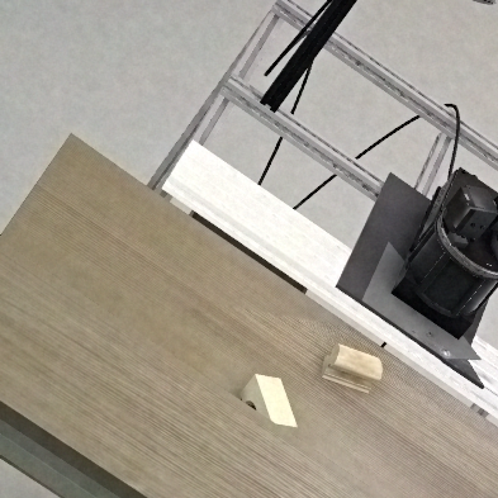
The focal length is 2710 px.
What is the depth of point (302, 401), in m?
2.610
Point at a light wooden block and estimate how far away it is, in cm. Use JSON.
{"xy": [364, 370], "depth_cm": 265.4}
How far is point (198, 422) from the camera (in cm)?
228.1
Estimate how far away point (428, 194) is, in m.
3.017
